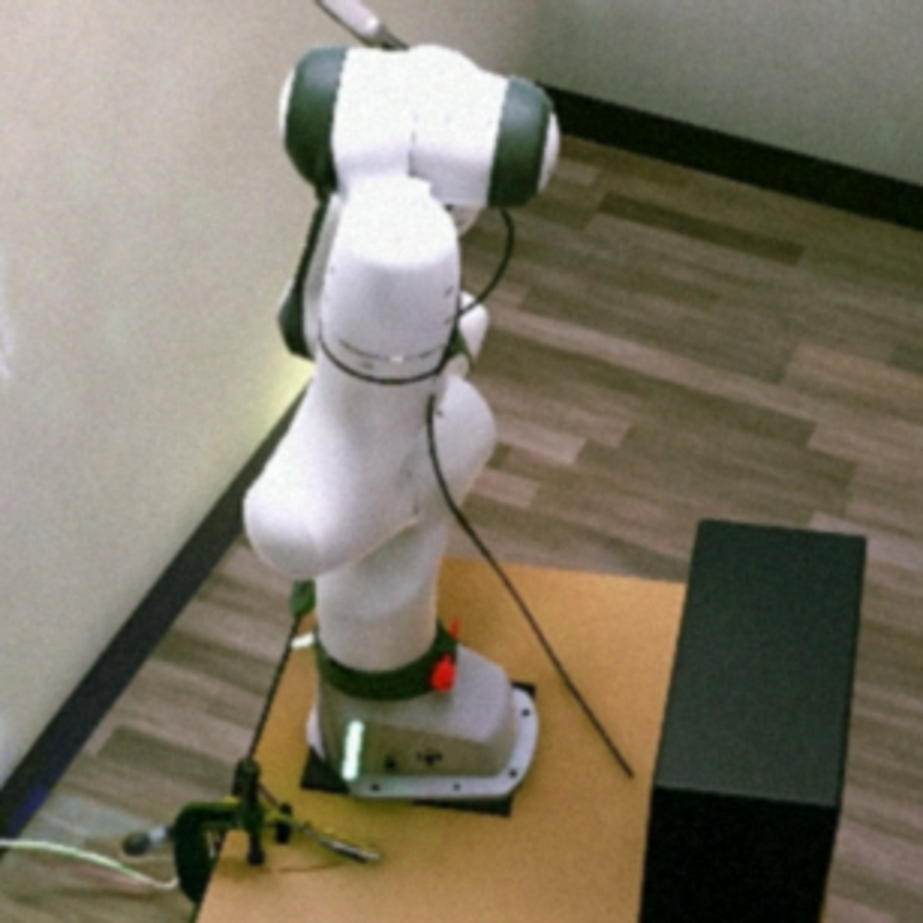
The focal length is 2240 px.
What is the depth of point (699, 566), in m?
1.875
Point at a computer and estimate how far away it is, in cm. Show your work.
Pixel: (702, 864)
Endpoints: (652, 776), (841, 800)
Size in pixels = √((841 - 652)² + (800 - 776)²) = 191 px
Real size ≈ 14.4 cm
Distance from the camera = focal length · real size / size in pixels = 2240 · 14.4 / 191 = 168.9 cm
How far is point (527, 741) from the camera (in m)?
2.169
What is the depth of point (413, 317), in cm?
174.6
